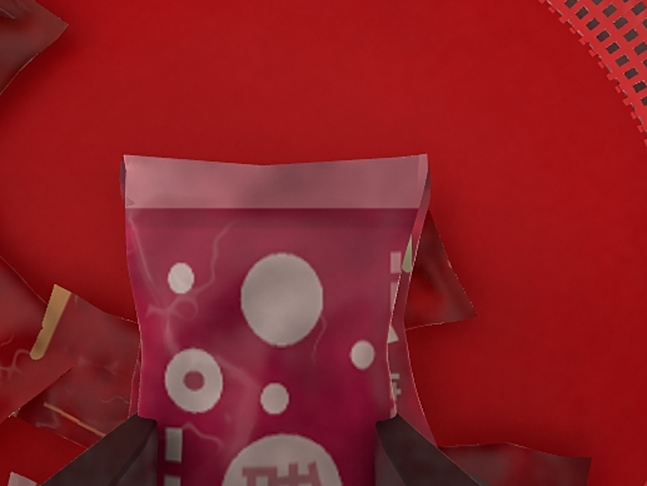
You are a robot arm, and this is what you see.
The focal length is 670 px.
How far apart are the surface at (106,68) and the surface at (566,67) in real space, point to point? Tell me briefly.
14 cm or so.
What is the Euclidean distance between the surface at (177,118) and the surface at (20,209)? Tell me briefly.
Around 5 cm, point to point.
what is distance of the surface at (11,197) to the camera
Tell me briefly.
18 cm from the camera.
Say the depth of the surface at (566,67). Tell me briefly.
20 cm, roughly.
